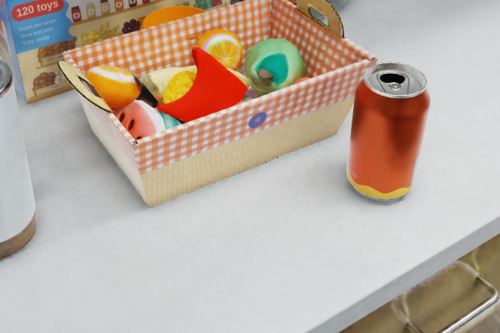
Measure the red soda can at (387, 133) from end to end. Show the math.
Real span ≈ 12.8 cm
Opposite edges: (379, 200), (397, 62)
Apparent span = √((397 − 379)² + (200 − 62)²) = 139 px
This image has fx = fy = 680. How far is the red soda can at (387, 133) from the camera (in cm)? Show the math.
Distance from the camera = focal length × real span ÷ apparent span = 680 × 12.8 ÷ 139 = 62.6 cm
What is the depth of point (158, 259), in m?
0.584
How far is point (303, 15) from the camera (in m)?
0.742
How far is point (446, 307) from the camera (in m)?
0.690
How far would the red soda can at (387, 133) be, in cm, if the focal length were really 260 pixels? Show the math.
Distance from the camera = focal length × real span ÷ apparent span = 260 × 12.8 ÷ 139 = 23.9 cm
